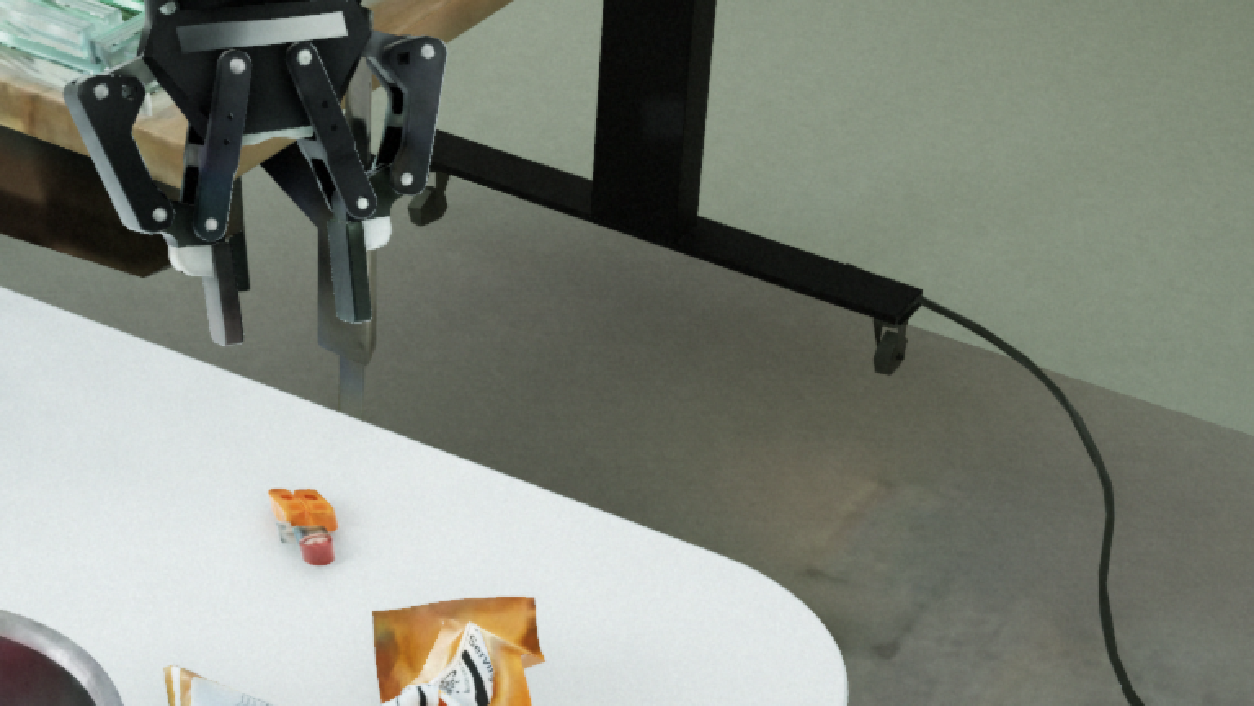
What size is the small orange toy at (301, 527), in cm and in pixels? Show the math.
Actual size ≈ 2.4 cm
Endpoints: (276, 527), (337, 527)
Apparent size = 337 - 276 = 61 px
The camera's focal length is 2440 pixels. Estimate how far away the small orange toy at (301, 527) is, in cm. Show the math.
Depth = focal length × actual size / apparent size = 2440 × 2.4 / 61 = 96.0 cm
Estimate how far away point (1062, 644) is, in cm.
213.0
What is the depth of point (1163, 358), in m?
2.566
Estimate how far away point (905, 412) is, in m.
2.437
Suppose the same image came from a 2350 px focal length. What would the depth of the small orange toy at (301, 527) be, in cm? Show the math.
Depth = focal length × actual size / apparent size = 2350 × 2.4 / 61 = 92.5 cm
